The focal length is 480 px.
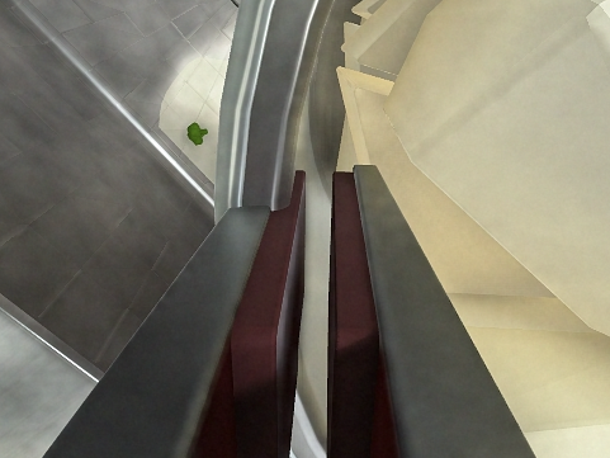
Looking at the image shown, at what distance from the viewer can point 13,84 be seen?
1.485ft

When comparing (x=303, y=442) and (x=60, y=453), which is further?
(x=303, y=442)

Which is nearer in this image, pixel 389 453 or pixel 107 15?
pixel 389 453

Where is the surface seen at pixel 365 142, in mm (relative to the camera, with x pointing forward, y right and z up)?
(80, 10, 14)

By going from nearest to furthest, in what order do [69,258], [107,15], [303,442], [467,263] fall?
[303,442] < [467,263] < [69,258] < [107,15]

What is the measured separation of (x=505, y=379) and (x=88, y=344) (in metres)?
0.321

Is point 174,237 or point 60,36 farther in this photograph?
point 60,36

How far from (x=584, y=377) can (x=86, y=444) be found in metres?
0.072

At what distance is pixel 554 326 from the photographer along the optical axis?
8.2 cm

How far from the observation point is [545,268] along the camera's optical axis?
0.060 m

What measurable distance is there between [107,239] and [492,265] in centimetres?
38.9

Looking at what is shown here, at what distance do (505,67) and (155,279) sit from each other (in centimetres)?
43.3

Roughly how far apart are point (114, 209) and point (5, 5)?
275mm

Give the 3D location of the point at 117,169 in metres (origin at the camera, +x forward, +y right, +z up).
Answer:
(0.509, -0.194, 0.062)

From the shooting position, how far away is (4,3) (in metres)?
0.534

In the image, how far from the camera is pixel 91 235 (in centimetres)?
40.8

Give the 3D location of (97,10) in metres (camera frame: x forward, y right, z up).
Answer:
(0.551, -0.232, 0.244)

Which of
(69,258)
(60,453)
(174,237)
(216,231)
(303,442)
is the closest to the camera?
(60,453)

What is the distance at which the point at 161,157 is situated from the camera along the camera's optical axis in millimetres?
610

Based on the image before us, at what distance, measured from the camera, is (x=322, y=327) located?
0.088 meters

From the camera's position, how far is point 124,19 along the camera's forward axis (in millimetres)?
555

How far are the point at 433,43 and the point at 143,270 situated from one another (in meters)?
0.411

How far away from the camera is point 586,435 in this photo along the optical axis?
0.205ft
